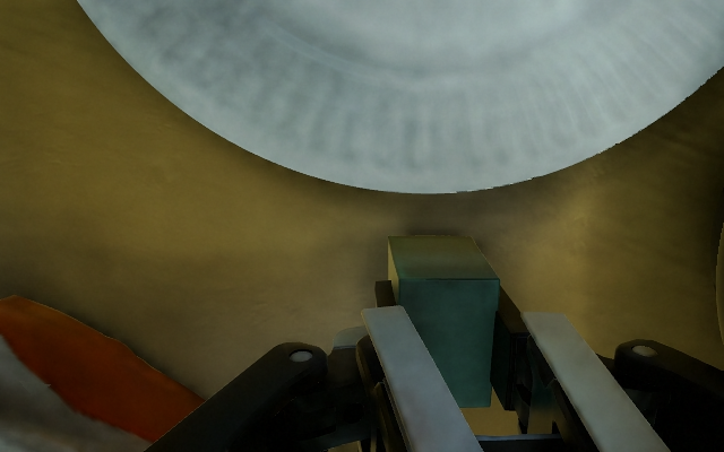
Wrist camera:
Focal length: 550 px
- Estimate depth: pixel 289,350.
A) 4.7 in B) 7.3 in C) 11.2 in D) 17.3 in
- A)
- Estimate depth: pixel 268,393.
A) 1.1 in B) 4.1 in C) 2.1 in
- B)
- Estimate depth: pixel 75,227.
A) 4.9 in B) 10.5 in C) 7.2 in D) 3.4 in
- C)
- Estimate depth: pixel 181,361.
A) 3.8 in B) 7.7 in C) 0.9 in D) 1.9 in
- B)
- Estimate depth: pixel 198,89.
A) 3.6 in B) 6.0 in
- B)
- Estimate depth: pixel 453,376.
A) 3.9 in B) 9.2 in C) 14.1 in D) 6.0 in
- D)
